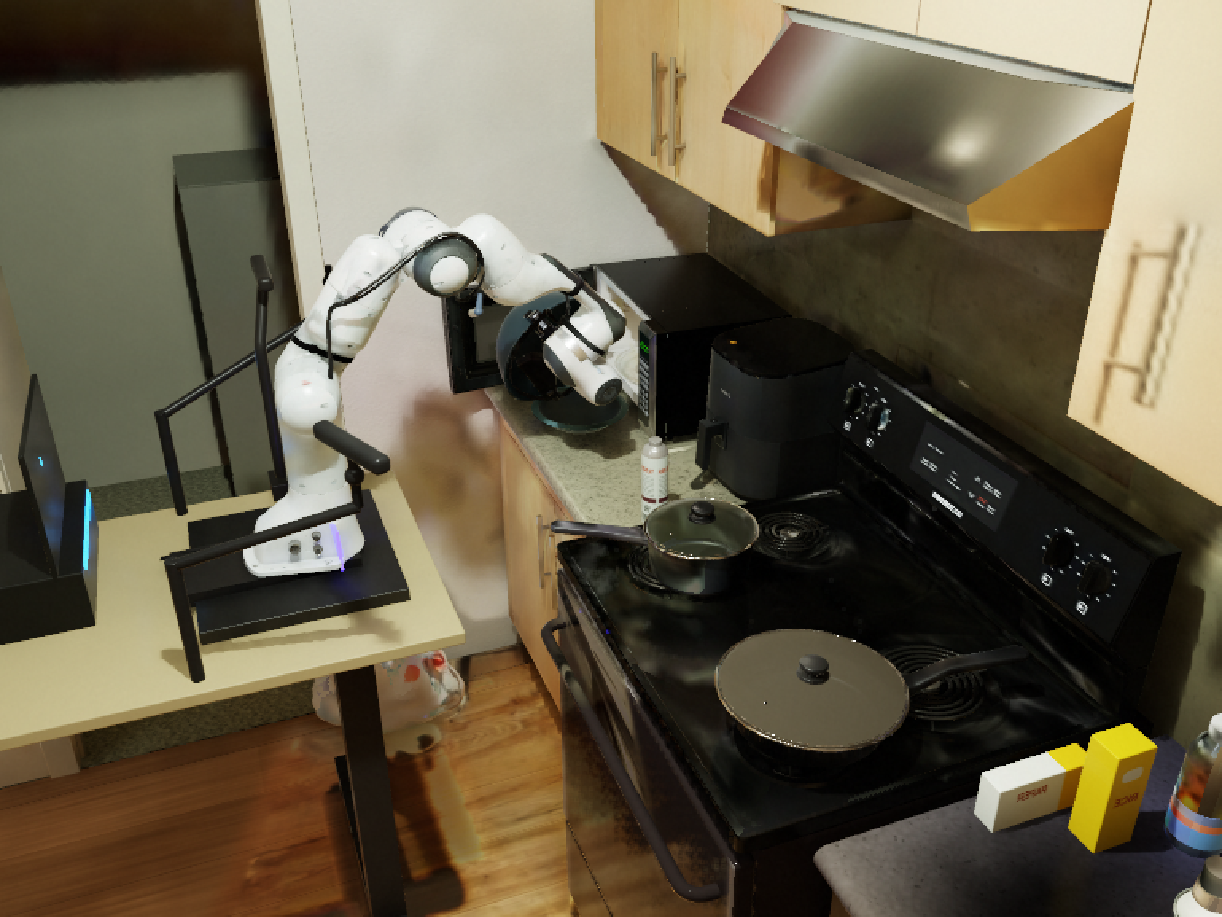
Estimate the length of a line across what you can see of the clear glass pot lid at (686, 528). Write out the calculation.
Real span ≈ 19.5 cm
Endpoints: (644, 528), (758, 528)
Span in the image = 758 − 644 = 114 px
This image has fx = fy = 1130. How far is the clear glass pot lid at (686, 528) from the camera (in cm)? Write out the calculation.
Depth = focal length × real span ÷ span in the image = 1130 × 19.5 ÷ 114 = 193.3 cm
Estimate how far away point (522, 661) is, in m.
3.30
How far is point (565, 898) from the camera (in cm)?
256.8
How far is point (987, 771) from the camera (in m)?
1.54
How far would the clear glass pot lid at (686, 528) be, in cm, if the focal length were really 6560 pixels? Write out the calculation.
Depth = focal length × real span ÷ span in the image = 6560 × 19.5 ÷ 114 = 1122.1 cm
